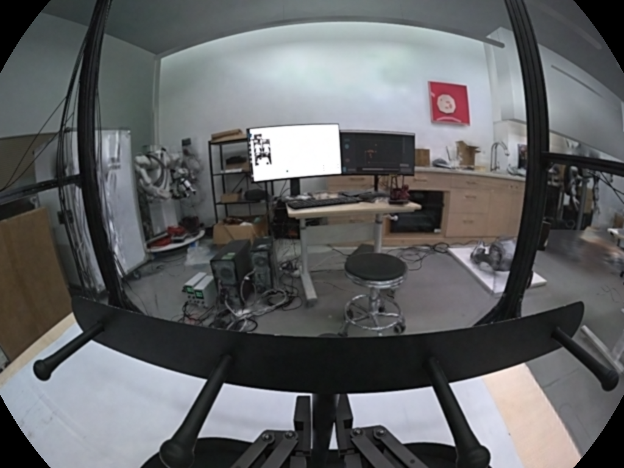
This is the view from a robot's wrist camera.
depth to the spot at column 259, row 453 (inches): 3
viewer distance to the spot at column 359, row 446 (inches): 3
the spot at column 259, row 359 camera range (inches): 3
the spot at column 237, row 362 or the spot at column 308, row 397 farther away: spot at column 308, row 397
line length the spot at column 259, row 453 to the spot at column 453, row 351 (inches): 3
